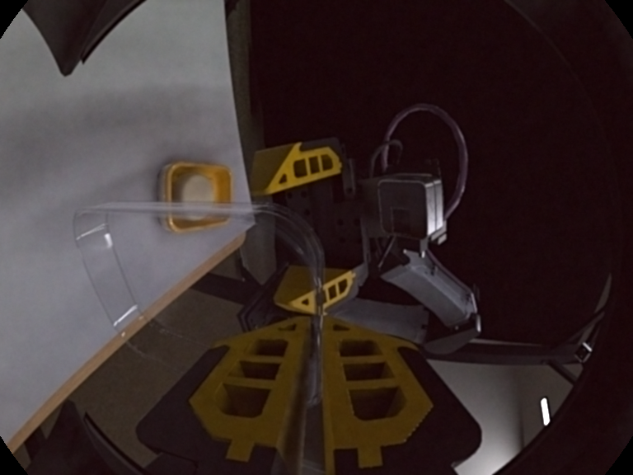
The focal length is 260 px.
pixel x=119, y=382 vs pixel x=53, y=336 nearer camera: pixel x=53, y=336
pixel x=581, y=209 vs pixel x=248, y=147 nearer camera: pixel x=581, y=209
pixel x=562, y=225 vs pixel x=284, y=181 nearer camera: pixel x=284, y=181
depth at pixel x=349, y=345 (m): 0.070
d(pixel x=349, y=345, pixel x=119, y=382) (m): 1.137
